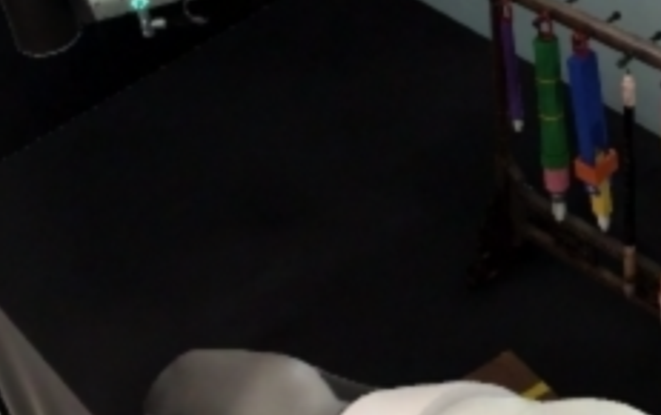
[request] How far does the camera sit from the spot at pixel (344, 58)? A rough figure will do. Reply in plain English.
[reply] The distance from the camera to the spot at pixel (344, 58) comes out to 1.7 metres.
[request] I want to know how far the blue brush at (585, 64) is from the spot at pixel (104, 7). A rough figure will do. Reply in plain English.
[reply] The vector from the blue brush at (585, 64) to the spot at pixel (104, 7) has a length of 0.4 metres.
[request] Work out which of the spot at pixel (27, 264) and the thick green cylinder at (547, 98) is closer to the camera. Reply in plain English.
[reply] Weighing the spot at pixel (27, 264) against the thick green cylinder at (547, 98) for camera distance, the nearer is the thick green cylinder at (547, 98).
[request] How much greater is the camera distance to the spot at pixel (87, 115) than to the spot at pixel (104, 7)? A rough figure will do. Reply in plain English.
[reply] The front-to-back separation from the spot at pixel (104, 7) back to the spot at pixel (87, 115) is 0.5 metres.
[request] Let me know the depth of the blue brush at (585, 64). A rough figure will do. Reply in plain English.
[reply] The z-distance from the camera to the blue brush at (585, 64) is 1.1 metres.
